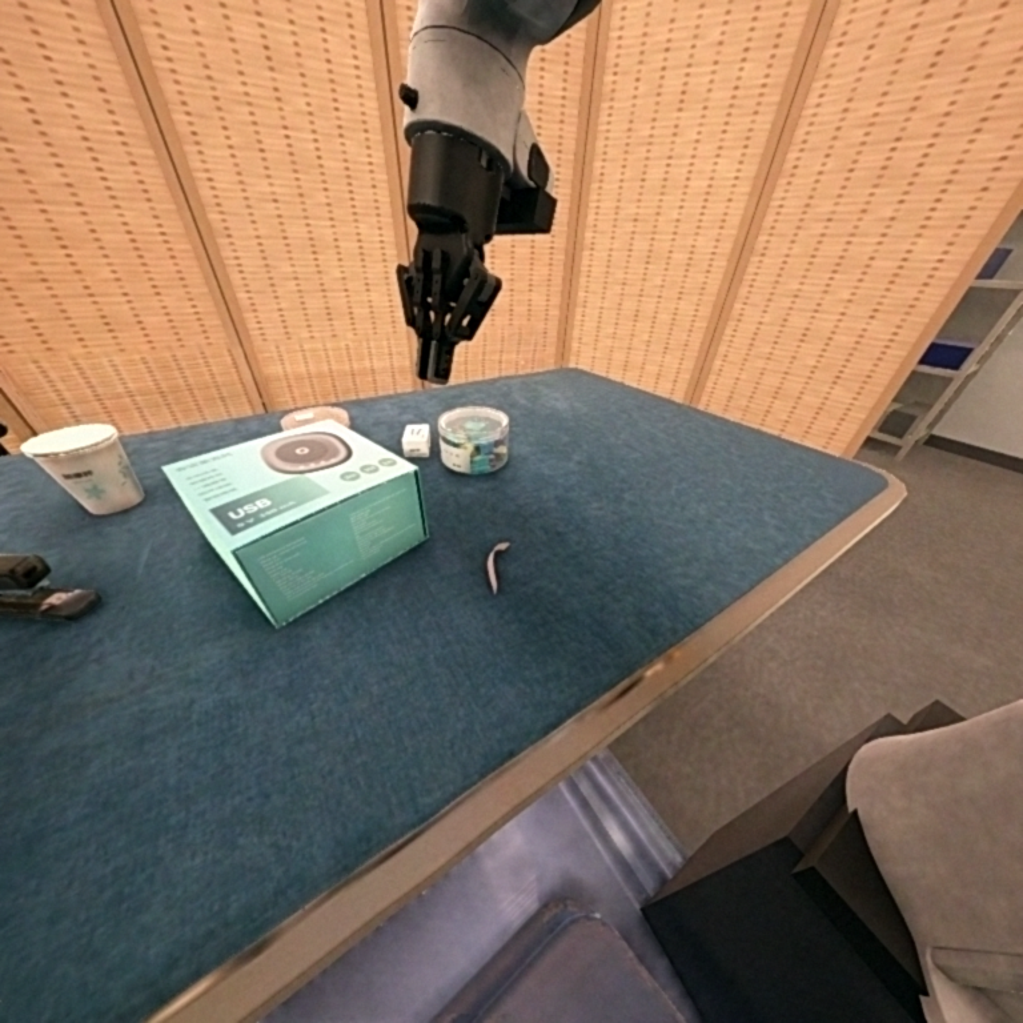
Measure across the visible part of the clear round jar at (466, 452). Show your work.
Real size ≈ 9.8 cm
Edges: (441, 454), (507, 451)
Apparent size = √((507 − 441)² + (454 − 451)²) = 66 px
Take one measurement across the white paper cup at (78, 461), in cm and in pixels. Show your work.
Real size ≈ 10.4 cm
Edges: (64, 429), (101, 514)
Apparent size = √((101 − 64)² + (514 − 429)²) = 93 px
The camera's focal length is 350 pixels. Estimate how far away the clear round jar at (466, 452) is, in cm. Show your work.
Distance from the camera = focal length × real size ÷ apparent size = 350 × 9.8 ÷ 66 = 52.0 cm
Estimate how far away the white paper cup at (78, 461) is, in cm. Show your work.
Distance from the camera = focal length × real size ÷ apparent size = 350 × 10.4 ÷ 93 = 39.1 cm
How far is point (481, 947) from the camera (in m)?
0.391
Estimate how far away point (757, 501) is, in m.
0.482
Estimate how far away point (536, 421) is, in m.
0.683
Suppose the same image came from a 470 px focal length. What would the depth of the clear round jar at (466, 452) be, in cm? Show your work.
Distance from the camera = focal length × real size ÷ apparent size = 470 × 9.8 ÷ 66 = 69.8 cm
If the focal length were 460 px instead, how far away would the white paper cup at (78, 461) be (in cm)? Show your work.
Distance from the camera = focal length × real size ÷ apparent size = 460 × 10.4 ÷ 93 = 51.4 cm
